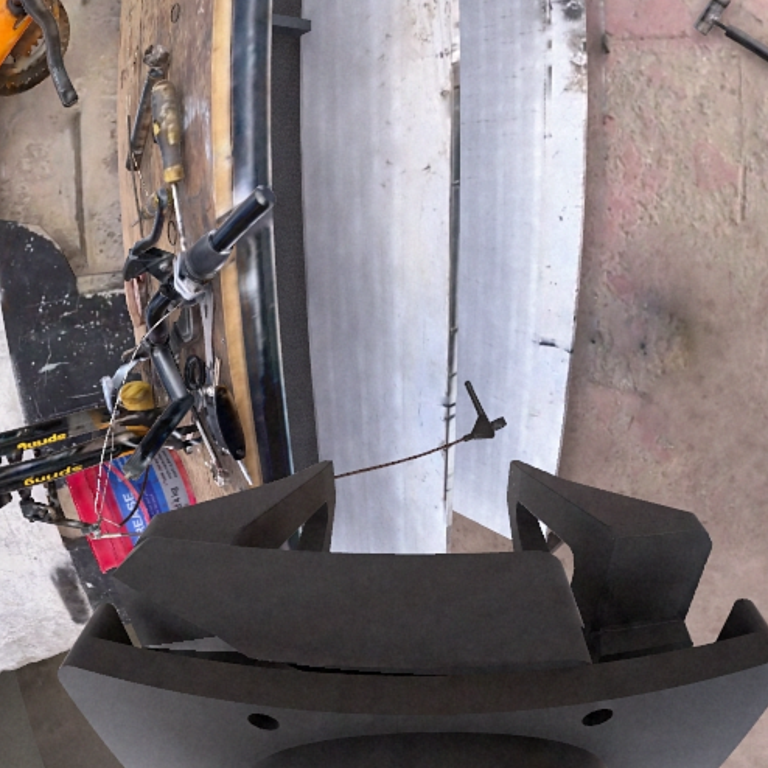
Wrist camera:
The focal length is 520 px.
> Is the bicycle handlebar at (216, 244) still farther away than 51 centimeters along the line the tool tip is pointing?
No
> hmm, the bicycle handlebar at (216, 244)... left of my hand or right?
For the bicycle handlebar at (216, 244), it's left.
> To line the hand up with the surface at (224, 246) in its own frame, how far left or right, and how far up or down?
The gripper should go 18.3 centimeters left and 3.6 centimeters up.
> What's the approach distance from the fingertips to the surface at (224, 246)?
Roughly 33.6 centimeters ahead of the tips.
